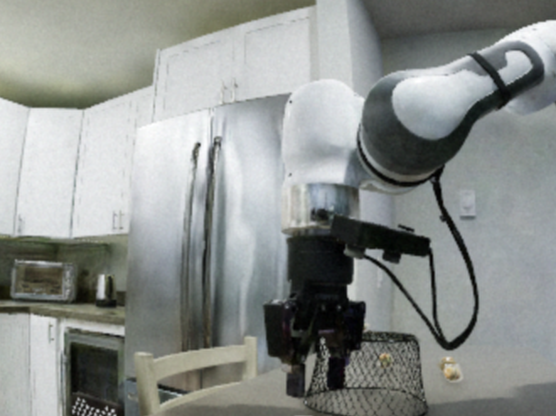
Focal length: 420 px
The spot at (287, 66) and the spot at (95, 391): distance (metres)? approximately 1.76m
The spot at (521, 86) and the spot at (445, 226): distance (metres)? approximately 1.60m
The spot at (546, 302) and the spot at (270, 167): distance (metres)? approximately 1.37m
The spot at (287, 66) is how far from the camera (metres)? approximately 1.69m
